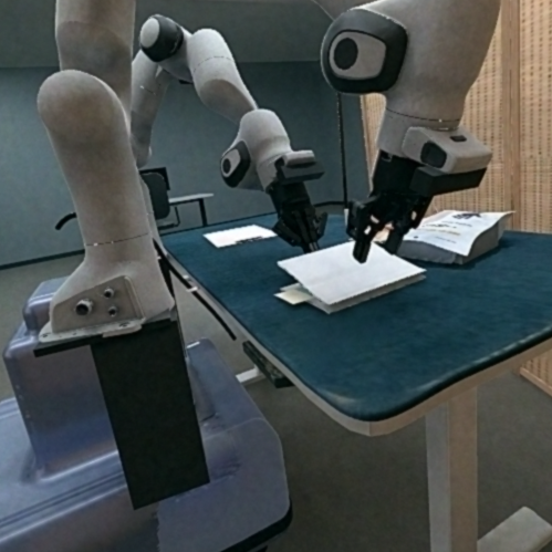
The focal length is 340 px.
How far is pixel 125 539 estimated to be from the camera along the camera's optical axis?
2.230ft

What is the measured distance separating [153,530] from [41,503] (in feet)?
0.748

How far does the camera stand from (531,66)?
1.105 meters

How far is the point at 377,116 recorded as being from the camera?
1.964m

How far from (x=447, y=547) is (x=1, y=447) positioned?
1.035 meters

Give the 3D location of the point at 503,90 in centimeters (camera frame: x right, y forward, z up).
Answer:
(80.2, 121.8, 66.3)

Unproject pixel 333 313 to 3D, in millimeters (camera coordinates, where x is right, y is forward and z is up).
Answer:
(84, 527, -53)

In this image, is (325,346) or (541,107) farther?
(541,107)

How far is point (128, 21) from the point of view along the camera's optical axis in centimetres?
48.4

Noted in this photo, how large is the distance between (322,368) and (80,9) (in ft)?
1.902

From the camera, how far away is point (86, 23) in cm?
44.4

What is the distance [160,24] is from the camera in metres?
0.744

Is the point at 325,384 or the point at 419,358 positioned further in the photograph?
the point at 419,358

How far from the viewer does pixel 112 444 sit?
2.624 feet

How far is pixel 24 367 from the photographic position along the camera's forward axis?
68.8cm

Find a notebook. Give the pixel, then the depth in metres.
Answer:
[347,289], 0.562 metres

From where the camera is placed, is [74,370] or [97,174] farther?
[74,370]

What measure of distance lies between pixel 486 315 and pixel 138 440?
1.902ft
